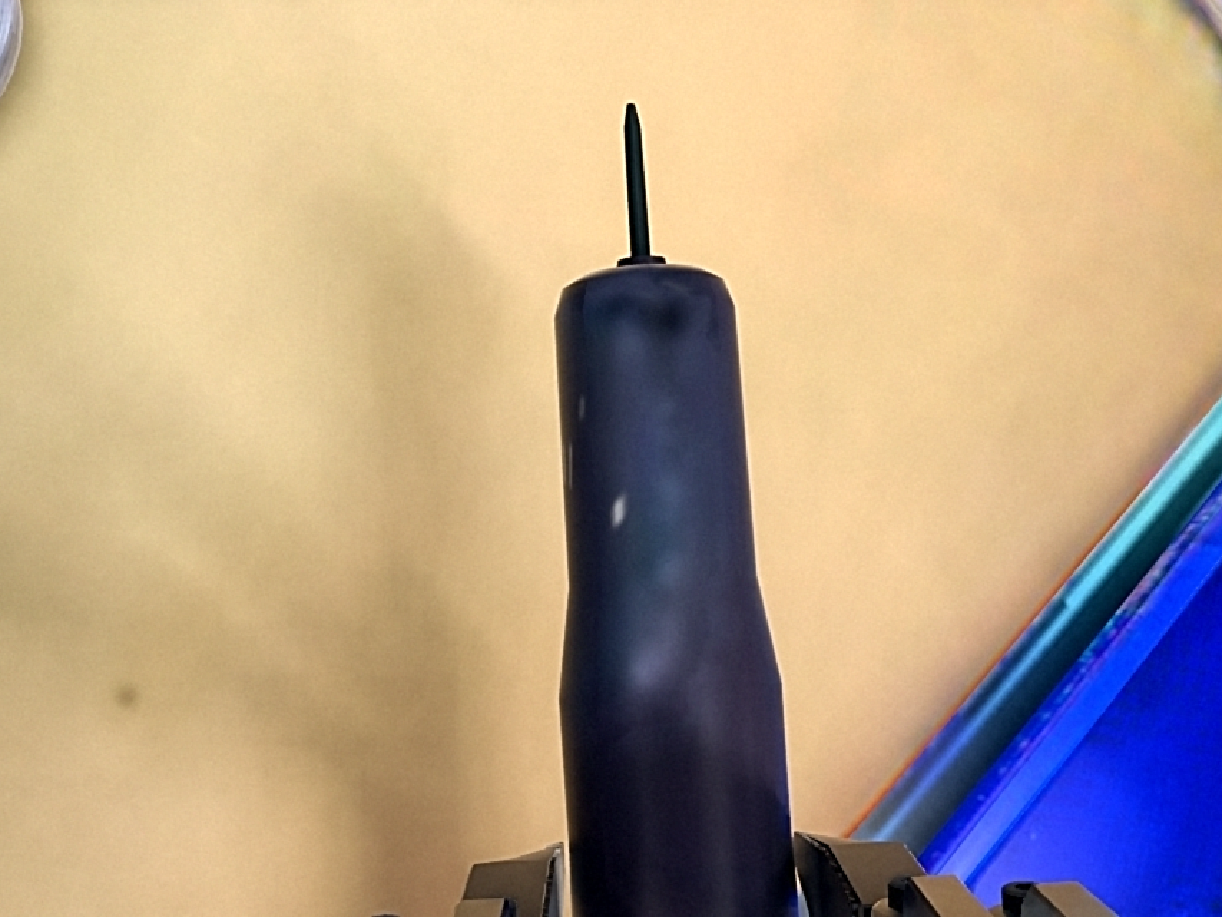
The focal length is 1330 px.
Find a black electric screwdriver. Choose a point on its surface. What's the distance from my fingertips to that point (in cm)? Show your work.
Where the fingertips would meet: pixel (679, 853), depth ≈ 22.5 cm
Black electric screwdriver: pixel (696, 678), depth ≈ 20.4 cm
Ahead = object depth - fingertip depth = 20.4 - 22.5 = -2.1 cm
Right of the fingertips ≈ 0.3 cm
Down from the fingertips ≈ -3.3 cm
Distance = √(ahead² + right² + down²) = √((-2.1)² + 0.3² + (-3.3)²) = 3.9 cm
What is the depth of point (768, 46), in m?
0.304
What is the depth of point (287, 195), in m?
0.270
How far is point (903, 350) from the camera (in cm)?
31.1
